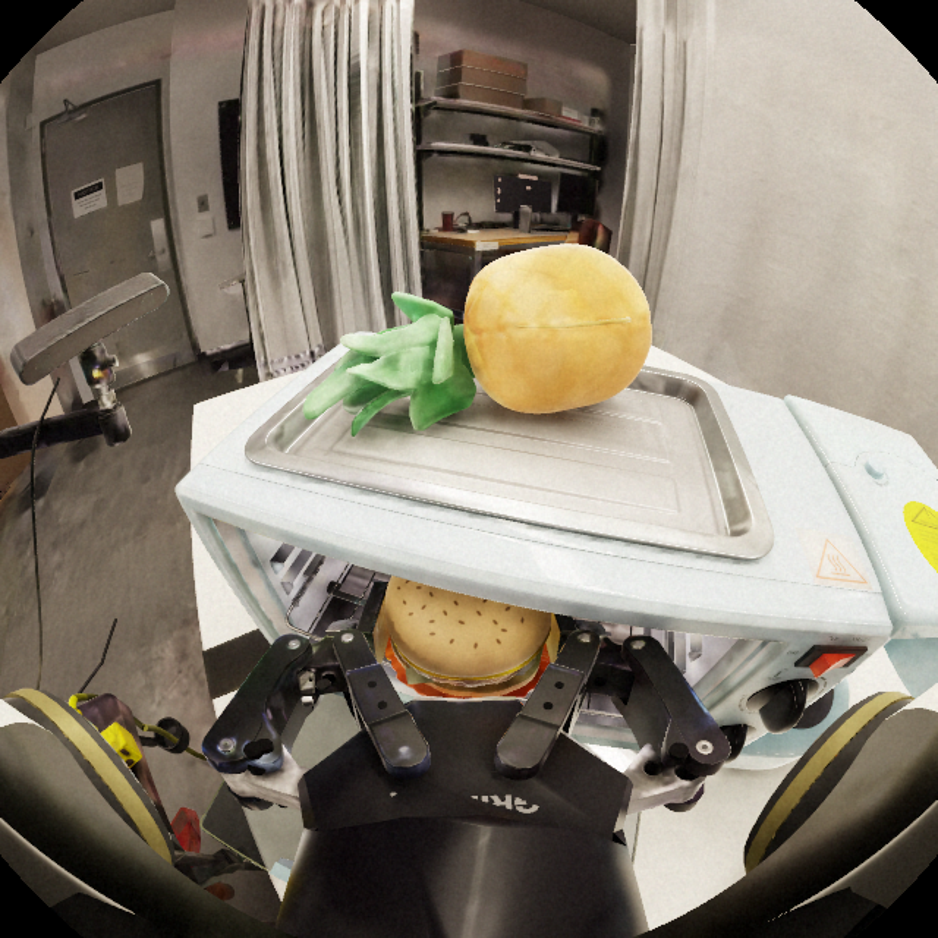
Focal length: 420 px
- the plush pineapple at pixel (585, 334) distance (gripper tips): 123 mm
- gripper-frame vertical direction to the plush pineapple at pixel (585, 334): up
